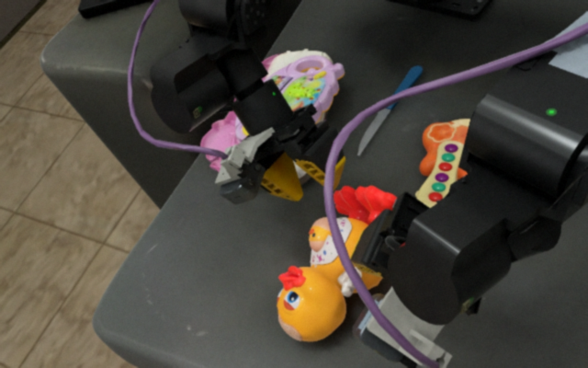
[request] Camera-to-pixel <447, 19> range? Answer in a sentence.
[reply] The camera is separated from pixel <447, 19> by 945 millimeters.
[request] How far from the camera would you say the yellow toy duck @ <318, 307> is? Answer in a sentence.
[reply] The yellow toy duck @ <318, 307> appears at a camera distance of 611 millimeters.
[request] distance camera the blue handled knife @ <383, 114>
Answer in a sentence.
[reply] The photo places the blue handled knife @ <383, 114> at a depth of 848 millimeters.
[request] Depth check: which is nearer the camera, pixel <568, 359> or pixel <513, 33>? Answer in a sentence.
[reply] Between pixel <568, 359> and pixel <513, 33>, the one that comes first in depth is pixel <568, 359>.
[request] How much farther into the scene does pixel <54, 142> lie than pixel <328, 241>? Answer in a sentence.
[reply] Taking pixel <328, 241> as the reference, pixel <54, 142> is farther away by 1106 millimeters.
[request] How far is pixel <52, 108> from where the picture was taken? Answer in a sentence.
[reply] The z-distance from the camera to pixel <52, 108> is 1853 millimeters.
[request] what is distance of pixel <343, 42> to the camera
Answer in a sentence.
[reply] In camera coordinates, pixel <343, 42> has a depth of 984 millimeters.
